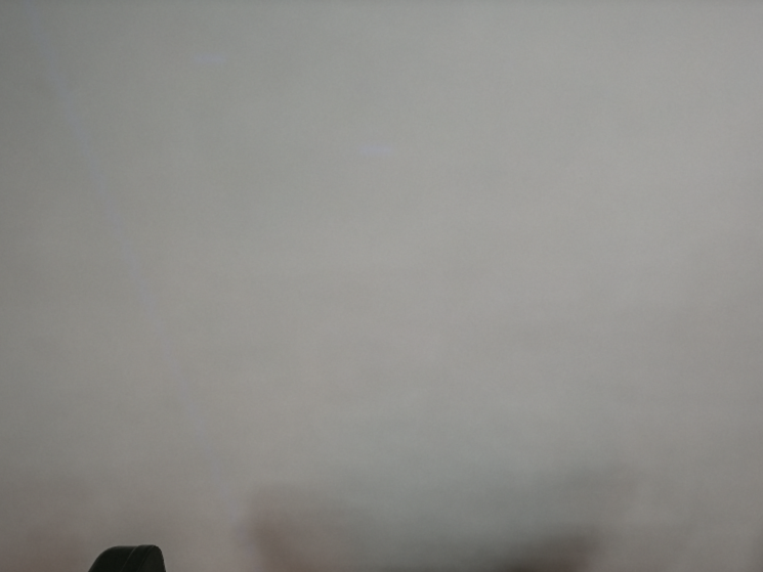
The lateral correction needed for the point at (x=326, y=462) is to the left.
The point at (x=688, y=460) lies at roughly 10 cm from the camera.
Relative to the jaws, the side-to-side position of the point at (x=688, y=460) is 3 cm right.
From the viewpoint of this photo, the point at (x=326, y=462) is 10 cm away.
